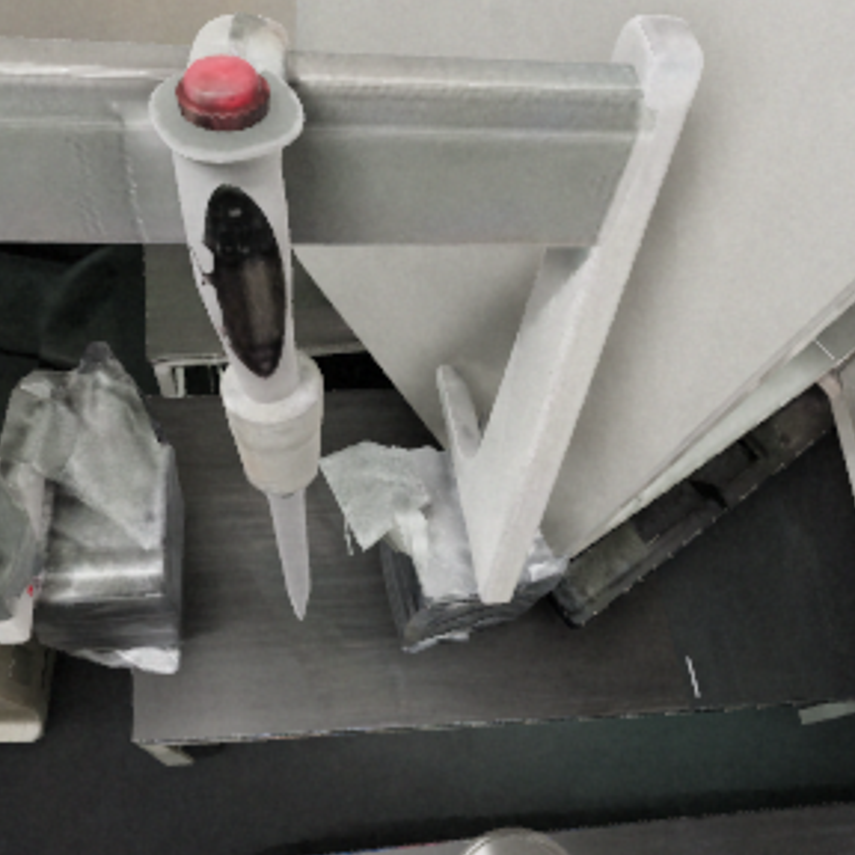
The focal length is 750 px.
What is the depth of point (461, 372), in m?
0.48
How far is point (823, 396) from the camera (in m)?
0.65
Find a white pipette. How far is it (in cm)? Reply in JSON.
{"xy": [224, 84], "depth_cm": 17.7}
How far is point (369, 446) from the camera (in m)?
0.47
